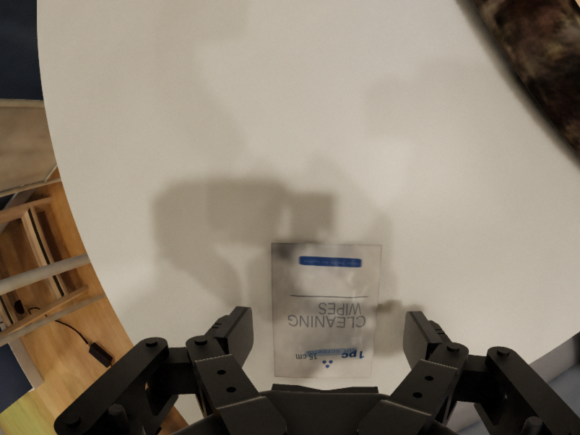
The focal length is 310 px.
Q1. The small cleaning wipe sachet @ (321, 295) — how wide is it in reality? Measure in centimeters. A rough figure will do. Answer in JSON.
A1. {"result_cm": 6}

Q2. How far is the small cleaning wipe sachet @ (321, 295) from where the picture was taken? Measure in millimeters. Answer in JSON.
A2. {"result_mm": 163}

